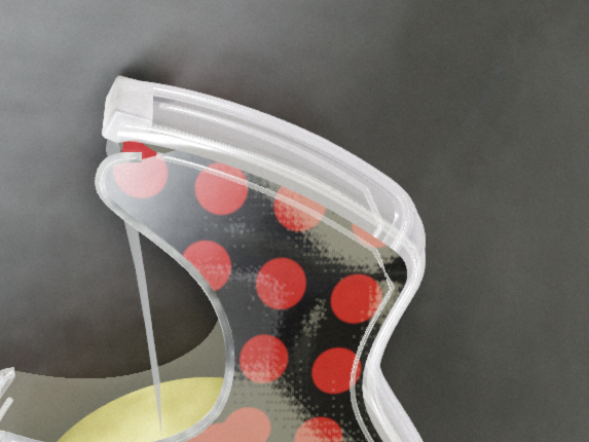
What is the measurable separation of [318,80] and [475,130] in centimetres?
2.0

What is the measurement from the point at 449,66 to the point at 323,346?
0.122ft

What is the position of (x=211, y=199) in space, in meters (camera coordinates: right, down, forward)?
(-0.009, -0.002, 0.173)

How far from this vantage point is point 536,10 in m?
0.187

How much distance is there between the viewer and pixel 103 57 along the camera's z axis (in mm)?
185

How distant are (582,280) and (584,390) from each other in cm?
1.6

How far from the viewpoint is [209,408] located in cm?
19.2

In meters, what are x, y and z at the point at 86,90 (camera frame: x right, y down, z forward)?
(-0.025, -0.016, 0.186)

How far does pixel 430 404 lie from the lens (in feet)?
0.674

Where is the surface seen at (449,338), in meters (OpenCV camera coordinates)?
(0.020, 0.015, 0.202)

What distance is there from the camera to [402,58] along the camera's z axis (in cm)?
18.8

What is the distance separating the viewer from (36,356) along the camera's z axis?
0.651ft

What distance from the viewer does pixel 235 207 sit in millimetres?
173

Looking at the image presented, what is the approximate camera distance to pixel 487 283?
0.654 feet

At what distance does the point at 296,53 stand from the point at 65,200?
34 millimetres

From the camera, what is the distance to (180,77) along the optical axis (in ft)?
0.612
